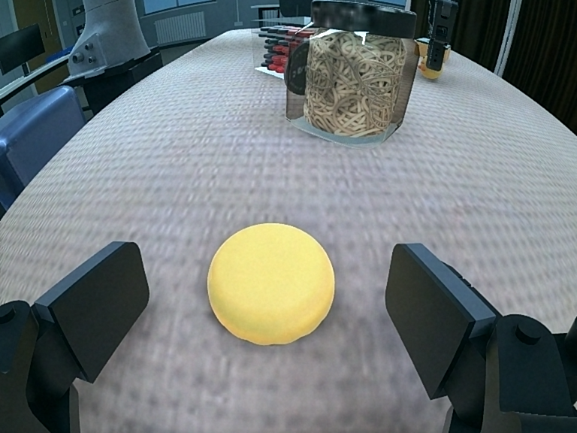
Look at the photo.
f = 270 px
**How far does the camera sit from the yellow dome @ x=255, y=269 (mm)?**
roughly 84 millimetres

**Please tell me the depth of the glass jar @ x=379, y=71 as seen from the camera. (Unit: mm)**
roughly 121 millimetres

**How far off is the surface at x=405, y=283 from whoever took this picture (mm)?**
roughly 62 millimetres

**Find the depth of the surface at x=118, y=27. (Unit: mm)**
roughly 361 millimetres

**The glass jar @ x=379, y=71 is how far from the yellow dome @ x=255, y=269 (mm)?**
roughly 116 millimetres

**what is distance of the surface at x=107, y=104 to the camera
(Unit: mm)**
roughly 455 millimetres

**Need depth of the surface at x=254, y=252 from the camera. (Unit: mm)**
roughly 89 millimetres

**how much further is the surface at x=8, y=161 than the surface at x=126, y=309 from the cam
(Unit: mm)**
roughly 150 millimetres

